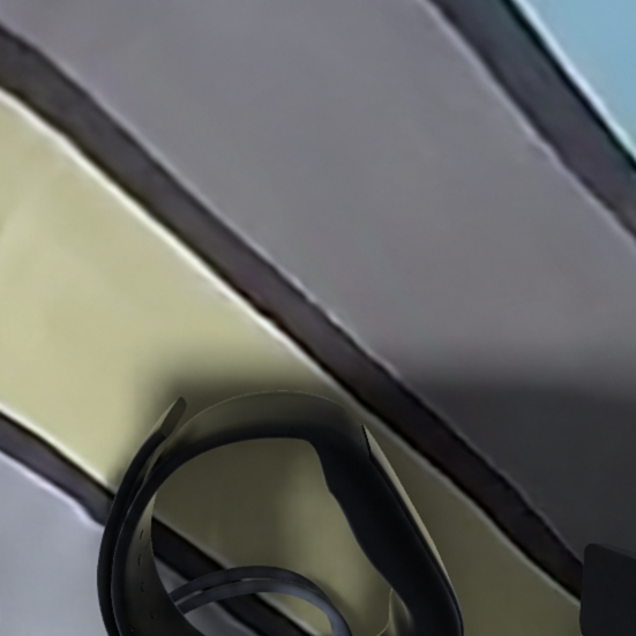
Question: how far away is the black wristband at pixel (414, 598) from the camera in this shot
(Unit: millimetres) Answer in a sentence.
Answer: The distance from the camera to the black wristband at pixel (414, 598) is 75mm.

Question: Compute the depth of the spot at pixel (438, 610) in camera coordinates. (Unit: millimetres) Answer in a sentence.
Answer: Measured from the camera, the spot at pixel (438, 610) is 76mm away.

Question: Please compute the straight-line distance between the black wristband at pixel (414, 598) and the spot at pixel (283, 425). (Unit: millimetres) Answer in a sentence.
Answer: The distance of the black wristband at pixel (414, 598) from the spot at pixel (283, 425) is about 35mm.

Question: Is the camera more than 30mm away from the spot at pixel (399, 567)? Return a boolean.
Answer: True

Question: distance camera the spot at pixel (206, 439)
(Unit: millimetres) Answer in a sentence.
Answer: In this image, the depth of the spot at pixel (206, 439) is roughly 70mm.

